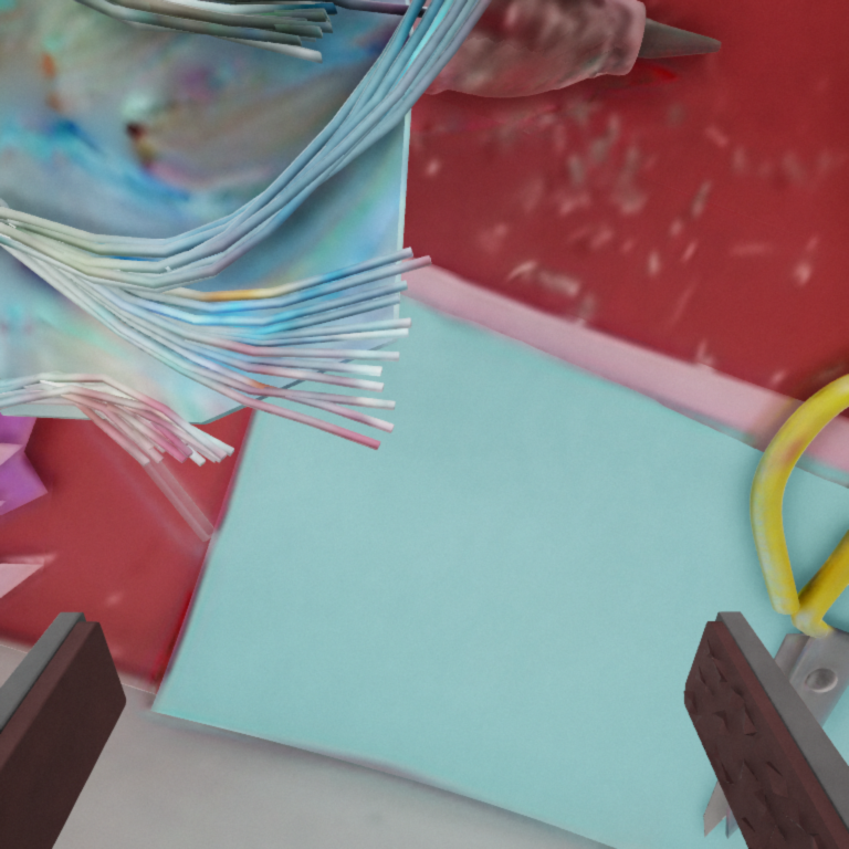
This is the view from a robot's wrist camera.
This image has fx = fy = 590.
What 3D move, in the hand's own frame, puts the fingertips on the surface at (x=494, y=289)? Answer in a sentence. You'd move 1.1 inches right, 1.0 inches up and 5.5 inches forward.
Should you shift left or right to be lined up with the surface at (x=584, y=782)? Tell me briefly. Right, that's it.
Give me the side offset to the surface at (x=168, y=758), measured from the fingertips. Tell me briefly. Just about 4.5 inches left.
Up or down from the gripper's aim in the wrist cam: how far to the surface at (x=584, y=782)? Answer in a sentence. The surface at (x=584, y=782) is 8.0 inches down.
What forward distance along the approach axis separates the fingertips from the surface at (x=584, y=782)? Tell me briefly. 4.1 inches forward.
